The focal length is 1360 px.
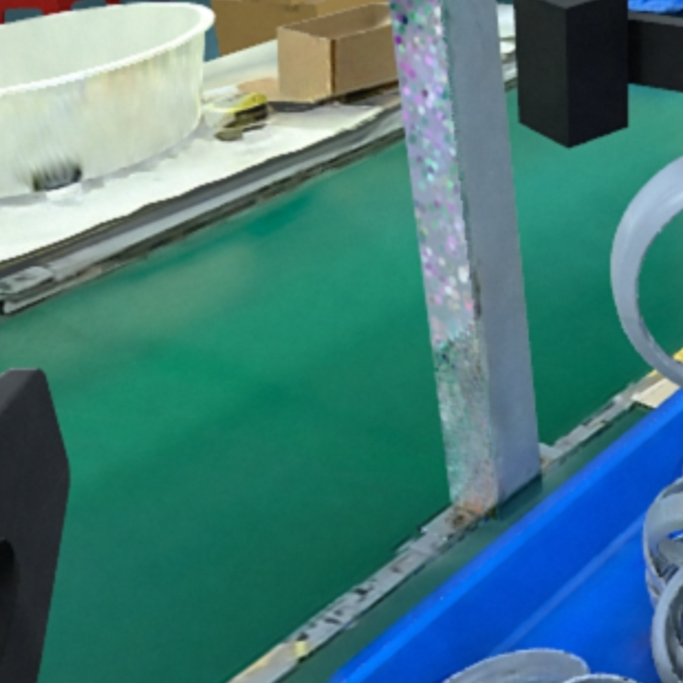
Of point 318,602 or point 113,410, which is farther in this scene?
point 113,410

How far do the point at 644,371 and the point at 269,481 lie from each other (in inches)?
7.80

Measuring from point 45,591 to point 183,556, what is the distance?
1.595 ft

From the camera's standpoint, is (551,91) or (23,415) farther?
(551,91)

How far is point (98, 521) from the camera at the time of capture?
0.636 metres

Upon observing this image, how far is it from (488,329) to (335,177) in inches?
19.79

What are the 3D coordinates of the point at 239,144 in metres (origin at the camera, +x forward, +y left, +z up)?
(1.093, 0.083, 0.159)

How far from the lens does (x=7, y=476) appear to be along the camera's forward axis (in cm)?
11.1

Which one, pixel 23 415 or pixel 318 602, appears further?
pixel 318 602

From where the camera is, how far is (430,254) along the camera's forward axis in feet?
1.778

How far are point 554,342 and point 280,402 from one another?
0.492 feet

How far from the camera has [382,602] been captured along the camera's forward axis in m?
0.546

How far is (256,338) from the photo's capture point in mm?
788

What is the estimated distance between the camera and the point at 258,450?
2.206 ft

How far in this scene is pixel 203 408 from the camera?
2.362 feet

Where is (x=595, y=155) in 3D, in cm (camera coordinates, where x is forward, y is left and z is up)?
(99.1, -18.9, 13.8)

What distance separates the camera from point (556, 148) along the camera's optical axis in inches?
40.03
